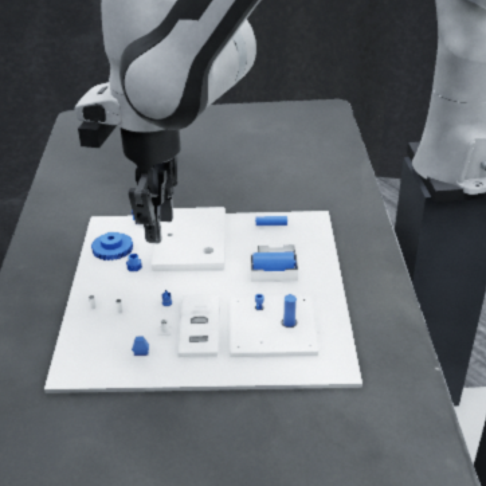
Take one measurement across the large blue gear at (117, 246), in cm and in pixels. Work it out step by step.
Real size: about 6.2 cm
Edges: (91, 246), (132, 246)
Size in pixels = 132 - 91 = 41 px
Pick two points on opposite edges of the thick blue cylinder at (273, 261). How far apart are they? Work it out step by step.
Real size: about 6.0 cm
Edges: (252, 262), (295, 260)
Size in pixels = sqrt((295 - 252)^2 + (262 - 260)^2) = 43 px
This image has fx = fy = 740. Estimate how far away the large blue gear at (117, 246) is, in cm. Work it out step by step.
Distance = focal length * real size / size in pixels = 740 * 6.2 / 41 = 111.9 cm
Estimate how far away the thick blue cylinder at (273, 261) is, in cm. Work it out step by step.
Distance = focal length * real size / size in pixels = 740 * 6.0 / 43 = 103.3 cm
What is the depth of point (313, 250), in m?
1.112
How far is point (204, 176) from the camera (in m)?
1.313
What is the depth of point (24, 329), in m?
1.002
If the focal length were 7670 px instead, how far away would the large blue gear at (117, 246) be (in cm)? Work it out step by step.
Distance = focal length * real size / size in pixels = 7670 * 6.2 / 41 = 1159.9 cm
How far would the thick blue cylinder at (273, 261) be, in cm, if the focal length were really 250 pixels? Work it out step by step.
Distance = focal length * real size / size in pixels = 250 * 6.0 / 43 = 34.9 cm
